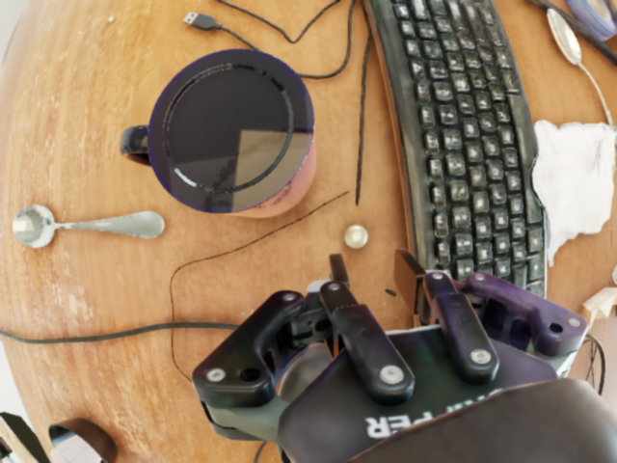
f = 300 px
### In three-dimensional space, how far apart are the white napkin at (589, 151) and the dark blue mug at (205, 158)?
roughly 30.4 centimetres

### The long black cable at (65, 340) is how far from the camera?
Looks like 22.2 centimetres.

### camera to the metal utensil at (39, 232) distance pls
Depth: 22.7 centimetres.

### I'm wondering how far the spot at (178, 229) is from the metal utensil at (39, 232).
Looks like 17.6 centimetres.

